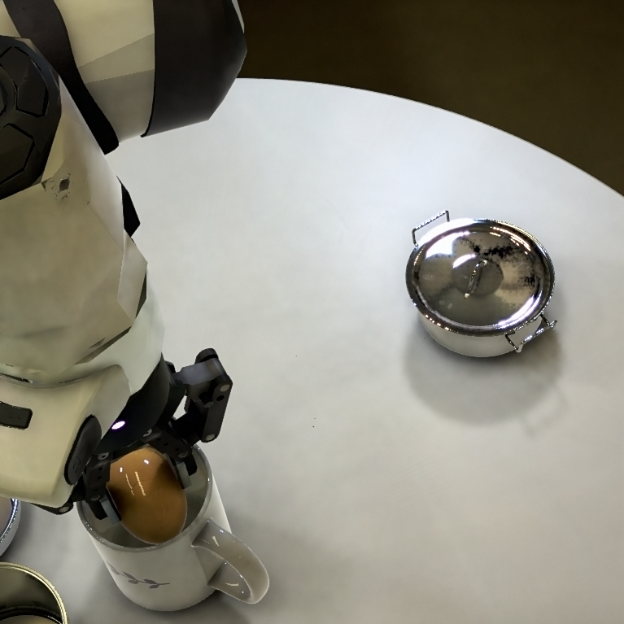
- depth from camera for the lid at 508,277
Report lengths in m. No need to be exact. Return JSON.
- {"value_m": 0.88}
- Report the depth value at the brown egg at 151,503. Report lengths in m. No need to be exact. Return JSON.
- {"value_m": 0.75}
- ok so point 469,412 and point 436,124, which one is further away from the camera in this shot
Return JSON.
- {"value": "point 436,124"}
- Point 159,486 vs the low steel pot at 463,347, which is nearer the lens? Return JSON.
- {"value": "point 159,486"}
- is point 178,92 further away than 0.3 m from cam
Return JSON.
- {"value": true}
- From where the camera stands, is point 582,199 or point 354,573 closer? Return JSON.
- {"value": "point 354,573"}
